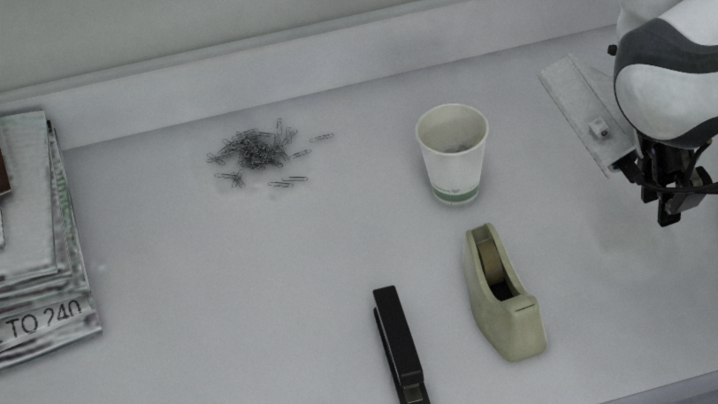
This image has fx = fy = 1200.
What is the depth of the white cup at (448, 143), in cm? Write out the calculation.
Real size ≈ 12.5 cm
Edge pixels: (438, 201), (456, 103)
Size in pixels = √((456 - 438)² + (201 - 103)²) = 100 px
Depth = focal length × real size / size in pixels = 1200 × 12.5 / 100 = 150.0 cm
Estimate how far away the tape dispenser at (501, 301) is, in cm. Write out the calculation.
Real size ≈ 16.3 cm
Edge pixels: (466, 230), (529, 358)
Size in pixels = √((529 - 466)² + (358 - 230)²) = 143 px
Depth = focal length × real size / size in pixels = 1200 × 16.3 / 143 = 136.8 cm
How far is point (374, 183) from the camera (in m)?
1.53
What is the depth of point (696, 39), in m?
0.85
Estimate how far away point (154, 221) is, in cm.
150.5
